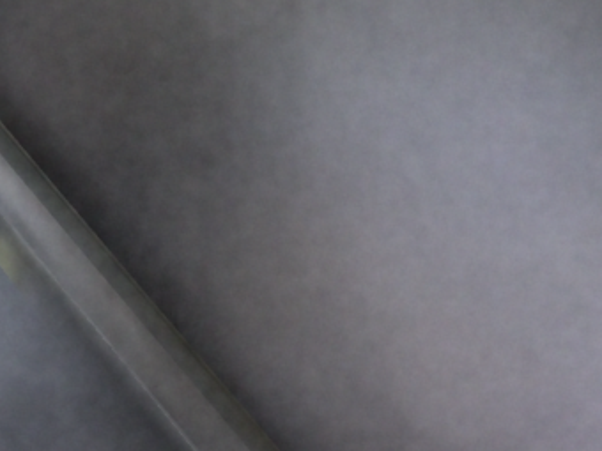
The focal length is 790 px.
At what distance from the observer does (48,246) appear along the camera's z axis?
9.3 centimetres

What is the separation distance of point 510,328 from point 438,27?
0.135 feet

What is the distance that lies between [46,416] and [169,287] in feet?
0.10

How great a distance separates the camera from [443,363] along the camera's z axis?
113mm

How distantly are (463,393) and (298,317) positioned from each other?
25 millimetres

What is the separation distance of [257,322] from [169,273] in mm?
16

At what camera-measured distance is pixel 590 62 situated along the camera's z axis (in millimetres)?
108

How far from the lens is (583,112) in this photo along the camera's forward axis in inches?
4.27

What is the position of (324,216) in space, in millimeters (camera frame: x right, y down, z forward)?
(3, -1, 116)

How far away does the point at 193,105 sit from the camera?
0.391 ft

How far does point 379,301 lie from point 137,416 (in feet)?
0.14

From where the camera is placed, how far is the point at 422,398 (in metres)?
0.11

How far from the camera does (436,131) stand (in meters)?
0.11

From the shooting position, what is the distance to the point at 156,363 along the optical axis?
0.297ft

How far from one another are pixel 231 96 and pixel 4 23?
0.134 feet

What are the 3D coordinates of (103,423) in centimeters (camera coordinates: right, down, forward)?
(-3.1, 3.2, 12.2)

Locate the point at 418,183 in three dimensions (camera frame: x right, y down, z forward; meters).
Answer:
(0.015, -0.006, 0.113)

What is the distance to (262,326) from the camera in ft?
0.39
